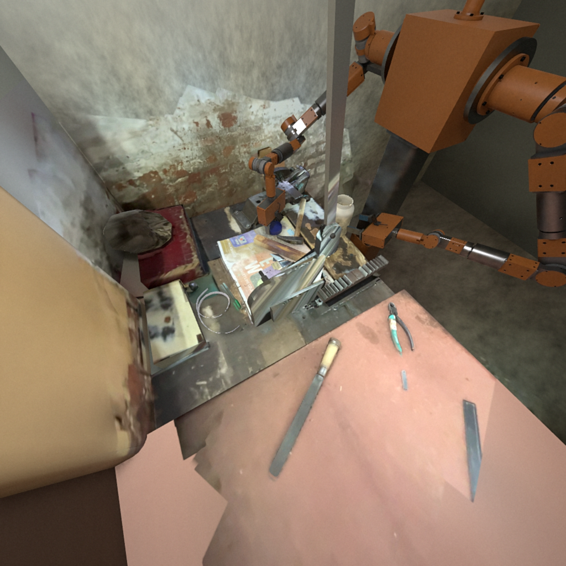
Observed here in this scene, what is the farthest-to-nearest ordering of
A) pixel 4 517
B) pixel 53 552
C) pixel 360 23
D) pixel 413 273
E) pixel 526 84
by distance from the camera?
pixel 413 273 > pixel 360 23 > pixel 526 84 > pixel 53 552 > pixel 4 517

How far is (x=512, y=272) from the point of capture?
651 mm

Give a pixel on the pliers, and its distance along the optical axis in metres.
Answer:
(394, 335), 0.725 metres

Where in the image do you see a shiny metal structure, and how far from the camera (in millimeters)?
[277,290], 678 millimeters

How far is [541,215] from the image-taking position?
1.813 feet

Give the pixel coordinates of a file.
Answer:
[326, 362]

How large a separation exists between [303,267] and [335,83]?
1.398 ft

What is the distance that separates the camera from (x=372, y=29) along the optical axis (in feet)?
2.431

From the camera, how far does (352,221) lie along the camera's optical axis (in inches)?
101.38

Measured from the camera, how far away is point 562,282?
59.1 cm

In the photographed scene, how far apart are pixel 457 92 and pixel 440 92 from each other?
47 mm

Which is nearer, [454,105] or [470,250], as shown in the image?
[454,105]

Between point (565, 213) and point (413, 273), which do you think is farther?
point (413, 273)

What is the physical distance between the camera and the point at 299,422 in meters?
0.598

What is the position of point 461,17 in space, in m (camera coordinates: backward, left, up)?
(-0.544, -0.453, 0.673)

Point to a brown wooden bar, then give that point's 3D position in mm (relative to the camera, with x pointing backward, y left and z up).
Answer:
(278, 246), at (-982, 19, 168)

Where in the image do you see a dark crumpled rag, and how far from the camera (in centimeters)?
(152, 230), 89.4 centimeters

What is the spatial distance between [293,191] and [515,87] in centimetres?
75.0

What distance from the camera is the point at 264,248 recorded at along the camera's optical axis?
3.337 feet

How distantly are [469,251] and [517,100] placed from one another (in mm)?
386

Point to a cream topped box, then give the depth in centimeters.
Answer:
(170, 319), 77.5 centimeters

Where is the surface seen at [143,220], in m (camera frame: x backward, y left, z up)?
(-0.885, 0.574, 0.257)

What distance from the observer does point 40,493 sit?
0.383 metres
